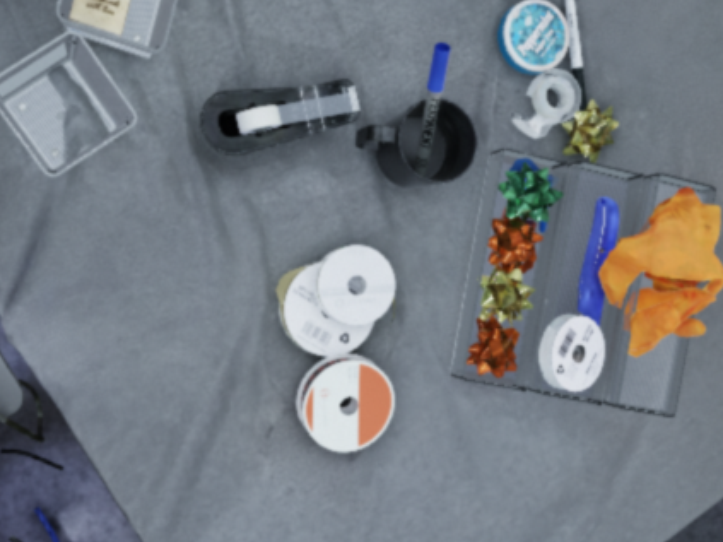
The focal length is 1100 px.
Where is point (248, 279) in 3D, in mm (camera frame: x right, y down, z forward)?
(-116, 10, 1138)

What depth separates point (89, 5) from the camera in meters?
1.075

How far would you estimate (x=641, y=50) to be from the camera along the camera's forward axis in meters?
1.273

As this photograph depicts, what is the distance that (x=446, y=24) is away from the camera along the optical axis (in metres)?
1.206

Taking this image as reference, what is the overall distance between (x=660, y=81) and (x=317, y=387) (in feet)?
1.779

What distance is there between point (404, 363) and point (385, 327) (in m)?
0.045

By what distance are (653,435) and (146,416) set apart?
58.9cm

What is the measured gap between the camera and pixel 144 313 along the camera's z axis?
1.111 m

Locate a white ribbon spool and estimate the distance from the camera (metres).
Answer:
(317, 332), 1.139 metres

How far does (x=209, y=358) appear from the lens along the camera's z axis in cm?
112.6

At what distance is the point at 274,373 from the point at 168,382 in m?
0.110

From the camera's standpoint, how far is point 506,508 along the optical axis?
121.8 cm

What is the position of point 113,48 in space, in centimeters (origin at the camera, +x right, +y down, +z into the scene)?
(-24.2, -21.5, 110.4)

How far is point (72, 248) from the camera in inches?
43.00

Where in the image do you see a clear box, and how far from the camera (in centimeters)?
[40, 113], 108.1 centimeters

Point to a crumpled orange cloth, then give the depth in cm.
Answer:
(675, 238), 113.7 cm

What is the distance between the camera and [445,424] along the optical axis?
119.9 cm
